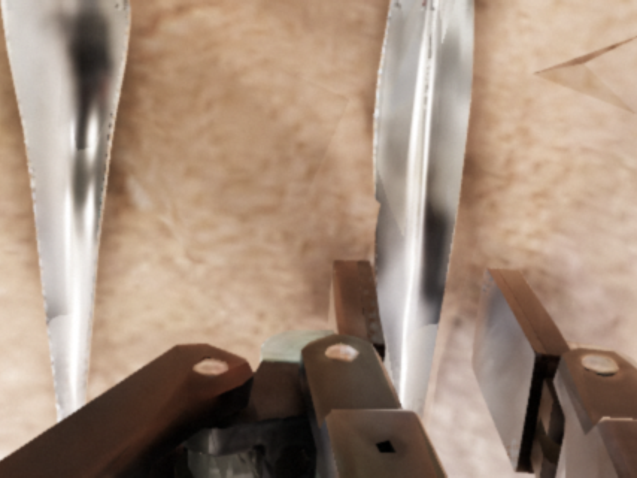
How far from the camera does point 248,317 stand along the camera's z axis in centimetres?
18.1

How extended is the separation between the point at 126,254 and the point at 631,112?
0.10 metres

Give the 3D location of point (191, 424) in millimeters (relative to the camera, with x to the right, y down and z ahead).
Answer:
(-16, 23, 112)

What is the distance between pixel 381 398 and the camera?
0.12 meters

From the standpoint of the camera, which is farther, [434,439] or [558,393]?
[434,439]

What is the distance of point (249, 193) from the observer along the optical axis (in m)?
0.18

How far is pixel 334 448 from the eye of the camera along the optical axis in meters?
0.10

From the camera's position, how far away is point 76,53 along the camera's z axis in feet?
0.52

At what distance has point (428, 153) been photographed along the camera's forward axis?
0.17 m

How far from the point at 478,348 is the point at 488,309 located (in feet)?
0.04

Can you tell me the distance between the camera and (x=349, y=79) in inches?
6.79

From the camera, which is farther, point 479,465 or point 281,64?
point 479,465

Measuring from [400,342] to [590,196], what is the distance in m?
0.05

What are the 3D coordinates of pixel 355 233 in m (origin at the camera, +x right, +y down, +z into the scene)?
(0.007, -0.001, 0.177)

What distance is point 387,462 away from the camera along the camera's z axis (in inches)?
3.74

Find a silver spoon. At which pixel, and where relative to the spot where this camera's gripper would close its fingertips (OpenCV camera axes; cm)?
[63, 111], offset (-6.5, -3.7, -1.4)

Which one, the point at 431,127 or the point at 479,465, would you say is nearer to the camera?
the point at 431,127
